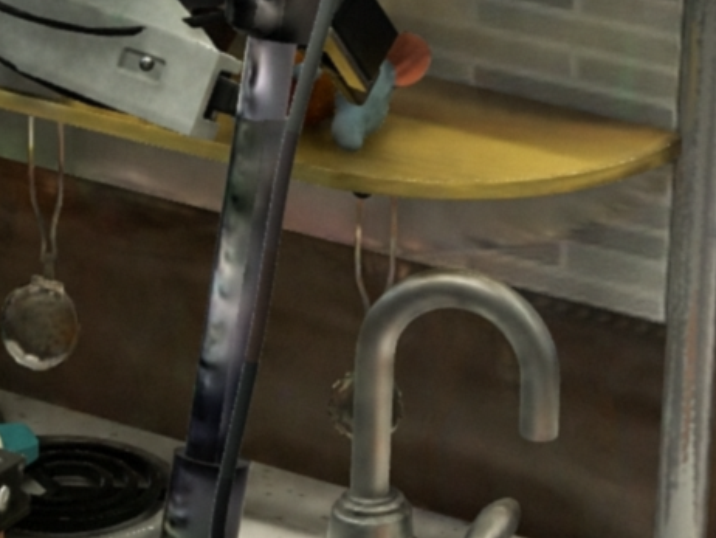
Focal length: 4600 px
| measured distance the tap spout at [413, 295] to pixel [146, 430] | 0.33 m |
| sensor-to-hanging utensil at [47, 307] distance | 2.36 m |
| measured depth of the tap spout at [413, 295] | 2.14 m |
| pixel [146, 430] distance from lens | 2.43 m |
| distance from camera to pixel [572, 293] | 2.23 m |
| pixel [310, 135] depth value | 2.15 m |
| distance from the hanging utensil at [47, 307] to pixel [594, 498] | 0.30 m |
